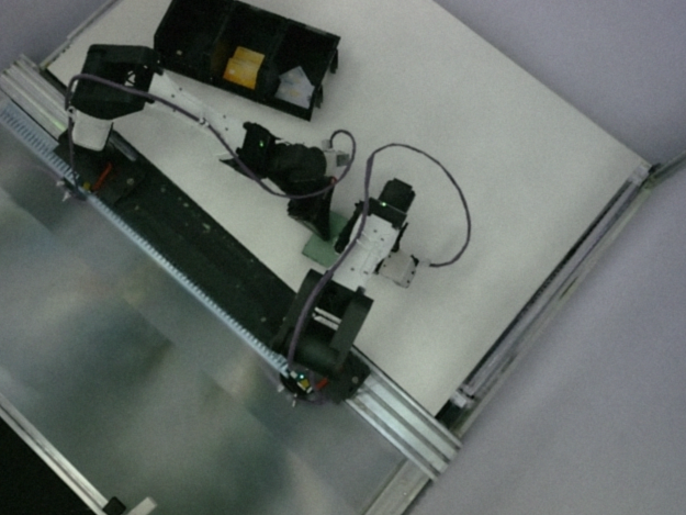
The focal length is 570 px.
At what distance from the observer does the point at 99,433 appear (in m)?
1.083

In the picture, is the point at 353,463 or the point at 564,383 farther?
the point at 353,463

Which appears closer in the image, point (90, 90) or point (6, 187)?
point (90, 90)

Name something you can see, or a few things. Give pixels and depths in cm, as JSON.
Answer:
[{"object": "black bin", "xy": [319, 55], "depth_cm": 126.8}, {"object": "black compartment box", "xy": [246, 19], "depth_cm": 124.8}]

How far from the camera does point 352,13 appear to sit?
1.296m

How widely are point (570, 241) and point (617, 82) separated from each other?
1.088 feet

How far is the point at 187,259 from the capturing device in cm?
115.5

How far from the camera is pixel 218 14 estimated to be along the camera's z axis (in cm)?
127.2

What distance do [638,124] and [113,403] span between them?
1205mm

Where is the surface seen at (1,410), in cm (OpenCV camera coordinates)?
(-65.0, 29.1, 109.2)

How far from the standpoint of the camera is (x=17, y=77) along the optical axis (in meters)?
1.251

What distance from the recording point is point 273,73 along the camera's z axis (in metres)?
1.212

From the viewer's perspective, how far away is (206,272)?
1150 millimetres

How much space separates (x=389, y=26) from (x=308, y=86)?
0.771 ft

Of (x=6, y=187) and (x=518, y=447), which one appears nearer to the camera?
(x=518, y=447)

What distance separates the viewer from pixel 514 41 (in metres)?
1.273

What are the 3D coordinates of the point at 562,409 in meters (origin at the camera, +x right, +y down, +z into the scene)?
(0.305, 0.210, 0.794)

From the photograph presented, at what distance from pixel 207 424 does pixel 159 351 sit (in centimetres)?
17.0
